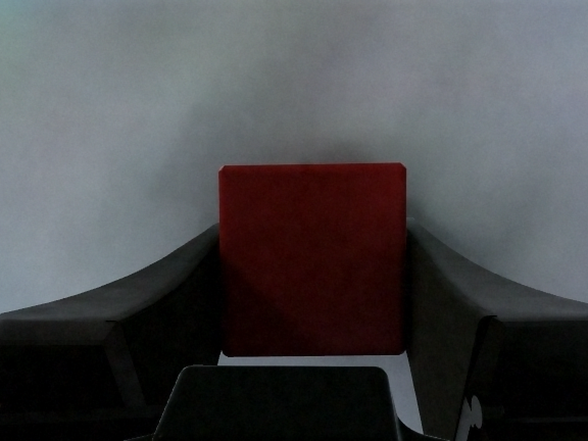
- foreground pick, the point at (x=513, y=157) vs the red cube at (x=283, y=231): red cube at (x=283, y=231)
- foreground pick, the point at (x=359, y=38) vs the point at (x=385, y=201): point at (x=385, y=201)
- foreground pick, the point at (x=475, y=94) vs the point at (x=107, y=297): point at (x=107, y=297)
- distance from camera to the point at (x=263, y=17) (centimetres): 14.7
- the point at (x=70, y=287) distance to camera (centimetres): 15.9
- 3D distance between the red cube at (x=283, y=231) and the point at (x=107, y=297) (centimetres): 4.2
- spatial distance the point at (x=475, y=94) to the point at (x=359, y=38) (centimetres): 4.8
